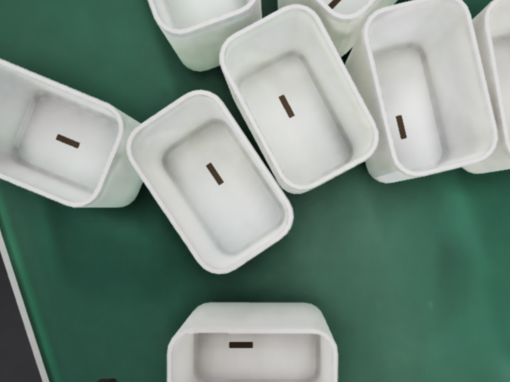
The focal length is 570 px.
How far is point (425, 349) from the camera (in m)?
0.194
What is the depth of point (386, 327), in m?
0.193
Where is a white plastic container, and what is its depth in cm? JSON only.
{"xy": [208, 373], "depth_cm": 19.1}
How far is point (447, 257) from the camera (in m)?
0.193
